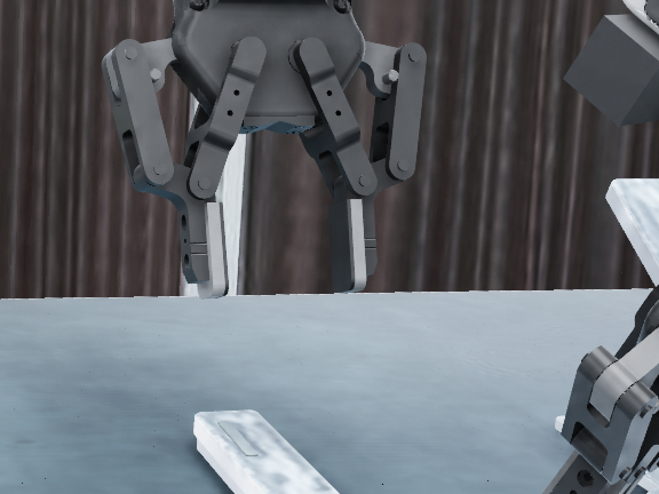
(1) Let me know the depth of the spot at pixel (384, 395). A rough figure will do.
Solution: 0.83m.
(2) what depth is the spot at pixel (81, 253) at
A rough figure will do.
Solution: 1.33m.
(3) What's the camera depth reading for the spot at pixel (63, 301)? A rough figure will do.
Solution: 0.98m.
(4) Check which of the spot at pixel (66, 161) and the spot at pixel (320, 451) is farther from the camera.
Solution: The spot at pixel (66, 161).
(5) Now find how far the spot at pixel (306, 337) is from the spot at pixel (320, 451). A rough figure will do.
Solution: 0.19m.
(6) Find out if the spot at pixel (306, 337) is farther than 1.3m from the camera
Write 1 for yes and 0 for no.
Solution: 0
